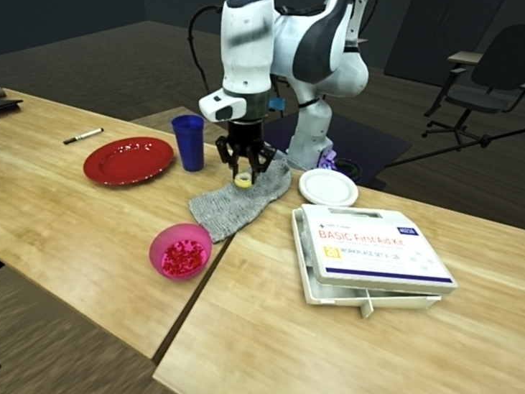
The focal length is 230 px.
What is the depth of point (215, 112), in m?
0.400
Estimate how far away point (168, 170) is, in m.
0.711
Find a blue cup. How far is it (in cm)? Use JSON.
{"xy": [189, 131], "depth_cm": 60.7}
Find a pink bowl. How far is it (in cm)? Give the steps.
Location: (162, 240)
Edges: (159, 273), (203, 228)
Size in the image = sqrt((203 - 159)^2 + (273 - 228)^2) = 63 px
Real size: about 12.2 cm
Depth = focal length * real size / size in the image = 230 * 12.2 / 63 = 44.5 cm
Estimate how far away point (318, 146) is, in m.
0.861
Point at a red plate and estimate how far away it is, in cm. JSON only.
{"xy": [128, 167], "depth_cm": 70.9}
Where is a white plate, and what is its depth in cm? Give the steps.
Location: (320, 190)
Edges: (298, 185), (357, 190)
Size in the image = sqrt((357 - 298)^2 + (190 - 185)^2) = 59 px
Real size: about 15.5 cm
Depth = focal length * real size / size in the image = 230 * 15.5 / 59 = 60.4 cm
